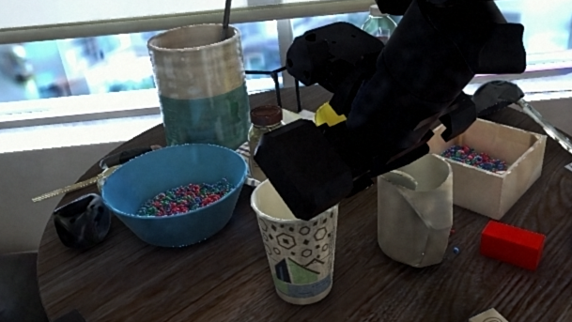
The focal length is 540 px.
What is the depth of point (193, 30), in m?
0.817
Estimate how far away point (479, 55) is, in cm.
28.0
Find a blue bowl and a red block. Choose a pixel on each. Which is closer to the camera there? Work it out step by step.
Blue bowl: at (193, 207), depth ≈ 68.5 cm
Red block: at (498, 237), depth ≈ 58.3 cm
Compare the depths: 58.3 < 68.5
Closer to the camera: red block
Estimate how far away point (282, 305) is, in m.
0.553
